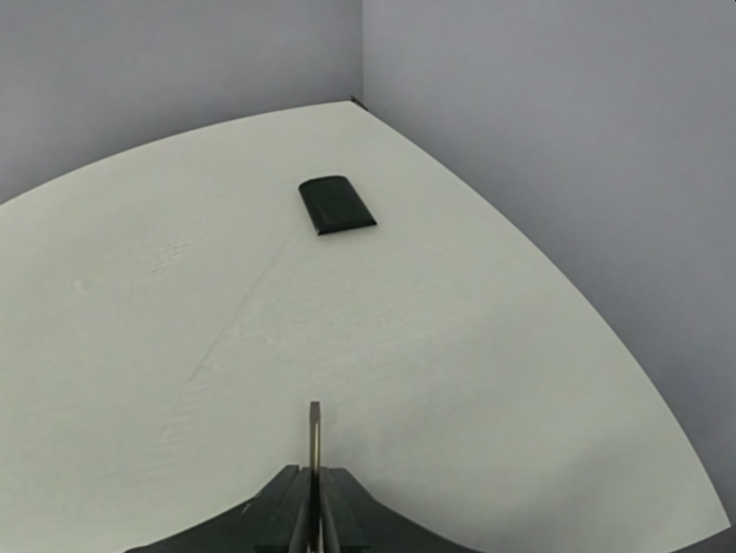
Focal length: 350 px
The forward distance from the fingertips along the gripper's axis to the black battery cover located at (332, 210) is 16.7 centimeters.
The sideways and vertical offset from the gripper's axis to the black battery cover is 1.0 centimeters to the right and 3.7 centimeters up.
